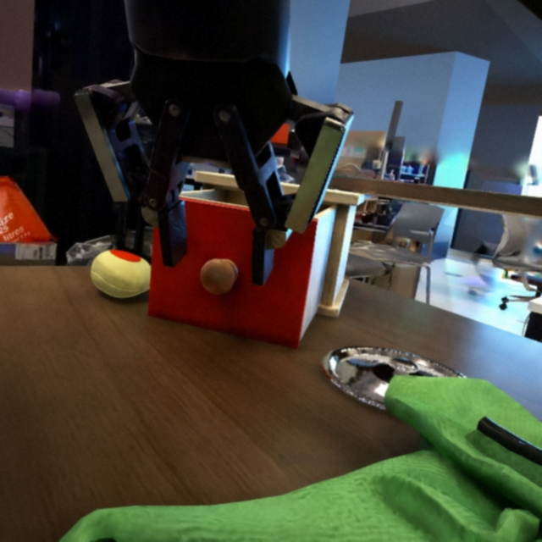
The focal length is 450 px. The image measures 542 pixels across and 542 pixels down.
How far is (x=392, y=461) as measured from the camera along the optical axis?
0.160 m

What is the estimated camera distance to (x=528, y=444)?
158mm

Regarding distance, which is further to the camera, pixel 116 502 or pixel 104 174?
pixel 104 174

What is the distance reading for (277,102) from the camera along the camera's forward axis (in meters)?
0.205

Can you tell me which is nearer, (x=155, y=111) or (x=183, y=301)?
(x=155, y=111)

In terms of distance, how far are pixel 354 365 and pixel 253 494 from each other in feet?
0.471

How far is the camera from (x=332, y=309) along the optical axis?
0.393 m

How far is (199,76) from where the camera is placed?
20.9 centimetres

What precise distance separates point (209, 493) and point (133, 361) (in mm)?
114

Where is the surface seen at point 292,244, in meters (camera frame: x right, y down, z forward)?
(0.014, -0.017, 0.293)

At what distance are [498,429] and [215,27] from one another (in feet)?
0.613

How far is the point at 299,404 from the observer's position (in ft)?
0.759

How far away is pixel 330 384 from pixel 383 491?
0.116 m

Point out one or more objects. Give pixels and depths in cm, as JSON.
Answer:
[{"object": "pale yellow ball", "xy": [124, 279], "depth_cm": 34.8}]

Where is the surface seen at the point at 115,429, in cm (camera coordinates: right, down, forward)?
(-6.5, 6.6, 18.7)

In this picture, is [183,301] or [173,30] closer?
[173,30]

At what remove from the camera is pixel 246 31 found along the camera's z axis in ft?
0.587

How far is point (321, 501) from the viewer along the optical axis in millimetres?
137
